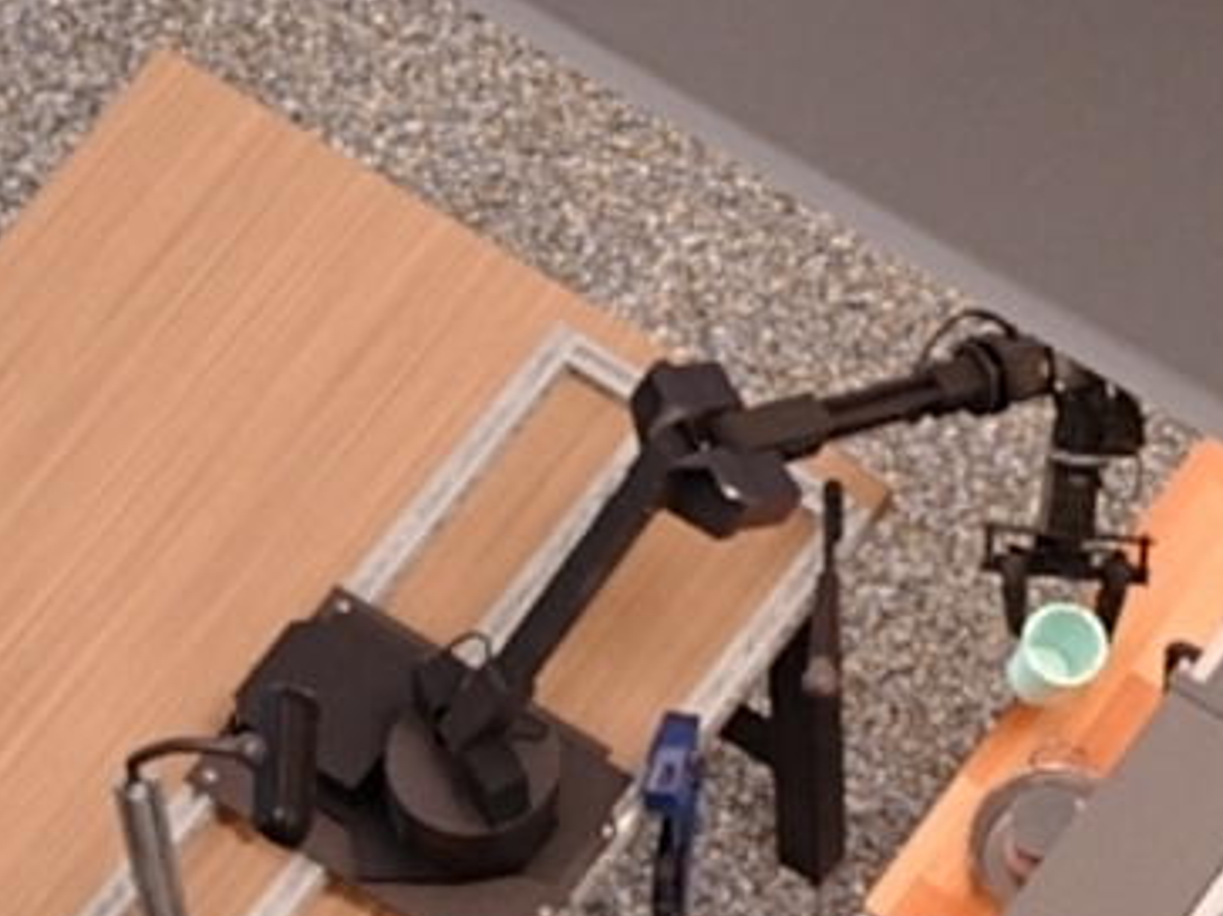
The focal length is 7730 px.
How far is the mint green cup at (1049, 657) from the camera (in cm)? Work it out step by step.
Actual size: about 6.4 cm
Endpoints: (1017, 690), (1091, 616)
Size in pixels = sqrt((1091 - 1017)^2 + (690 - 616)^2) = 105 px
Distance = focal length * actual size / size in pixels = 7730 * 6.4 / 105 = 471.2 cm
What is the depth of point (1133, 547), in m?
4.637
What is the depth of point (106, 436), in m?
4.715
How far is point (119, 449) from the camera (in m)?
4.710
